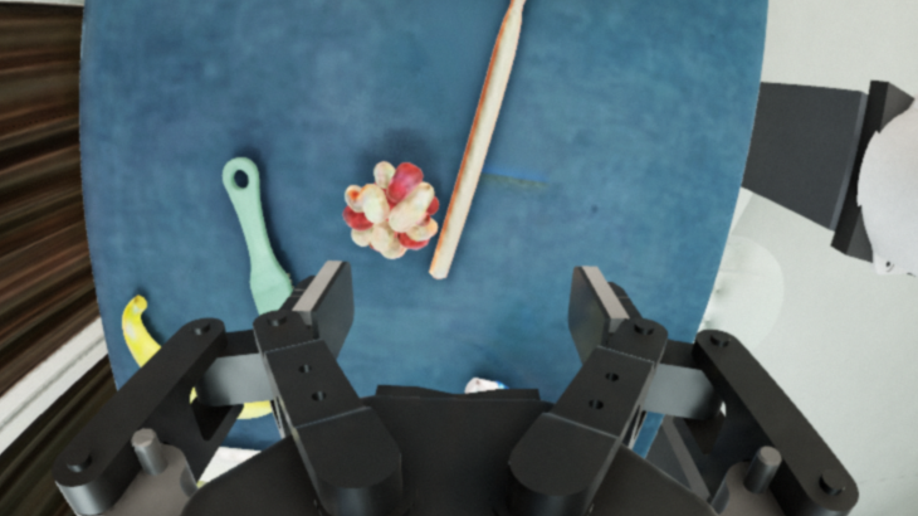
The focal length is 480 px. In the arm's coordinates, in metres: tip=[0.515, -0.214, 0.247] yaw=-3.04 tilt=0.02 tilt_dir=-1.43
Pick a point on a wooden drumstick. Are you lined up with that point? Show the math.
Wooden drumstick: pixel (504, 57)
Where the gripper would land: (464, 172)
Gap right in the image ≈ 0.028 m
Gap up in the image ≈ 0.086 m
Image right, in the arm's axes = (cos(yaw), sin(yaw)) = (cos(-3.04), sin(-3.04)) = (-0.995, -0.101)
Image up, in the arm's axes = (-sin(yaw), cos(yaw)) = (0.101, -0.995)
Move = gap right × image right + gap up × image up = 0.028 × (-0.995, -0.101) + 0.086 × (0.101, -0.995) = (-0.019, -0.088) m
New position = tip + move = (0.515, -0.214) + (-0.019, -0.088) = (0.496, -0.302) m
Distance to move = √((-0.019)² + (-0.088)²) = 0.090 m
Lined up (within 0.02 m)? 0.090 ≥ 0.02, so no
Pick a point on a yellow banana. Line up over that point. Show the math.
Yellow banana: pixel (136, 332)
Where the gripper would land: (464, 172)
Gap right in the image ≈ -0.319 m
Gap up in the image ≈ -0.149 m
Image right, in the arm's axes = (cos(yaw), sin(yaw)) = (cos(-3.04), sin(-3.04)) = (-0.995, -0.101)
Image up, in the arm's axes = (-sin(yaw), cos(yaw)) = (0.101, -0.995)
Move = gap right × image right + gap up × image up = -0.319 × (-0.995, -0.101) + (-0.149) × (0.101, -0.995) = (0.302, 0.180) m
New position = tip + move = (0.515, -0.214) + (0.302, 0.180) = (0.817, -0.034) m
Distance to move = √(0.302² + 0.180²) = 0.352 m
Lined up before moving (within 0.02 m)? 0.352 ≥ 0.02, so no
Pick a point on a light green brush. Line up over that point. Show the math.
Light green brush: pixel (265, 286)
Where the gripper would land: (464, 172)
Gap right in the image ≈ -0.162 m
Gap up in the image ≈ -0.093 m
Image right, in the arm's axes = (cos(yaw), sin(yaw)) = (cos(-3.04), sin(-3.04)) = (-0.995, -0.101)
Image up, in the arm's axes = (-sin(yaw), cos(yaw)) = (0.101, -0.995)
Move = gap right × image right + gap up × image up = -0.162 × (-0.995, -0.101) + (-0.093) × (0.101, -0.995) = (0.152, 0.109) m
New position = tip + move = (0.515, -0.214) + (0.152, 0.109) = (0.667, -0.105) m
Distance to move = √(0.152² + 0.109²) = 0.187 m
Lined up before moving (within 0.02 m)? 0.187 ≥ 0.02, so no
